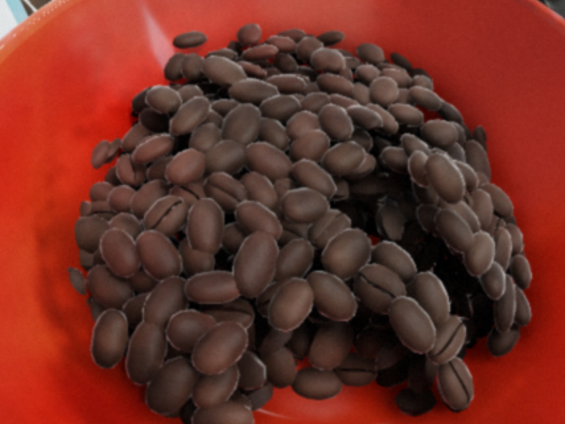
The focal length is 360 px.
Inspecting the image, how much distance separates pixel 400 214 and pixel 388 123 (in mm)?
25

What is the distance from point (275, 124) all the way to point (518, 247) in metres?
0.067

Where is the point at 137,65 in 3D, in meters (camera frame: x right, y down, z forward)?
(-0.040, -0.043, 0.090)

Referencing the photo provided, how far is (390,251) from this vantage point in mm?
68

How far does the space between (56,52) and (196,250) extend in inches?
2.43

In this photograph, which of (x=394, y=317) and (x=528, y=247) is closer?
(x=394, y=317)

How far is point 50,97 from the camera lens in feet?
0.231

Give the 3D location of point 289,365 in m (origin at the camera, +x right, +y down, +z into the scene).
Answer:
(0.002, 0.032, 0.070)

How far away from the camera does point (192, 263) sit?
0.066 m

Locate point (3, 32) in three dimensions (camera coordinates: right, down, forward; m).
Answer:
(-0.097, -0.068, 0.088)

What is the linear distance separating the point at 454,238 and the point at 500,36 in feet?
0.218

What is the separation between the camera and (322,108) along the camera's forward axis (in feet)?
0.284

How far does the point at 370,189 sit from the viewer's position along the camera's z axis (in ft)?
0.269

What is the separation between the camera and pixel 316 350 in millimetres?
70

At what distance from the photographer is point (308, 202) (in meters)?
0.071

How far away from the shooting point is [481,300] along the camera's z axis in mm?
76

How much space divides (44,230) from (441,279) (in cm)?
9.0

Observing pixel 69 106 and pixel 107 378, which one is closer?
pixel 107 378

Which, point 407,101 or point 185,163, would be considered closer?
point 185,163

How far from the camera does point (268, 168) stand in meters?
0.077
